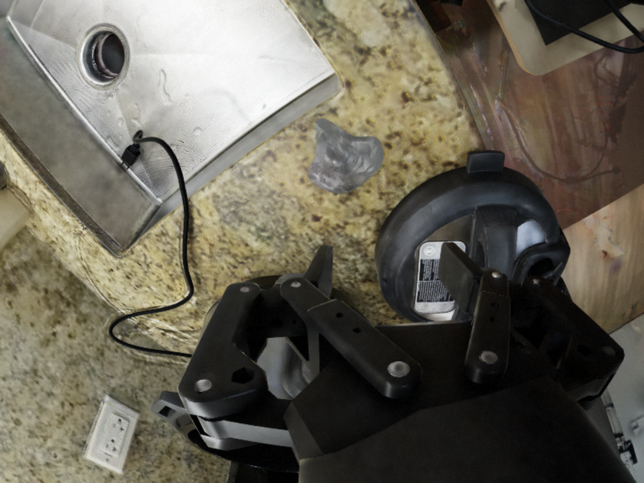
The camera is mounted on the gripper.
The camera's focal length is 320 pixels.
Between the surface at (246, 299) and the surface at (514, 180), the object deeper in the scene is the surface at (514, 180).
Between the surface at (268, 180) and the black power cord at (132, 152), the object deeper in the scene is the black power cord at (132, 152).
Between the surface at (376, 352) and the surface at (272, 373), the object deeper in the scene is the surface at (272, 373).
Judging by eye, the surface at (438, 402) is 68 millimeters from the camera.
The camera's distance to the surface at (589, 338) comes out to 77 millimeters.
